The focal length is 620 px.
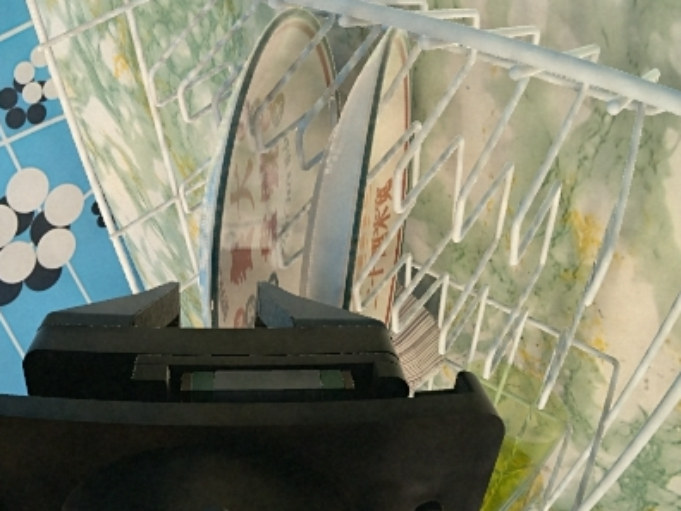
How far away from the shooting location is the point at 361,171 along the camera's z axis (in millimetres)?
176

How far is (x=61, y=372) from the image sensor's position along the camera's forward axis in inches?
4.16

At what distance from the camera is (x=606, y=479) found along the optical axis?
0.22 meters

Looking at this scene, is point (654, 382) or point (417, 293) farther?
point (417, 293)

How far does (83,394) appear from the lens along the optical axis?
10.8 centimetres

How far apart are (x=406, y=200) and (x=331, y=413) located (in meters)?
0.16

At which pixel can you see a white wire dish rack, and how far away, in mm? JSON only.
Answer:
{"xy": [344, 11], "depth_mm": 162}

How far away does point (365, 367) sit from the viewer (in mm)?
111

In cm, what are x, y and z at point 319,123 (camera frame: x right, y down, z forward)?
(-1.2, -7.6, 35.0)

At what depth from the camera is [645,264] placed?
0.969 feet

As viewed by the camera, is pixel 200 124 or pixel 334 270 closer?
pixel 334 270

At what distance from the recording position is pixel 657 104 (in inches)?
4.92

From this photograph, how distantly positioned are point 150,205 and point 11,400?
548mm

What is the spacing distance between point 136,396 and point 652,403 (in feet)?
1.14

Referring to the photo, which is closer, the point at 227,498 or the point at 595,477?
the point at 227,498

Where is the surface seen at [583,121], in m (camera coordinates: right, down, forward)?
(0.114, -0.058, 0.268)

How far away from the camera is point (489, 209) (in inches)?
13.39

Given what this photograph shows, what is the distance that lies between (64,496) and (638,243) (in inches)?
11.07
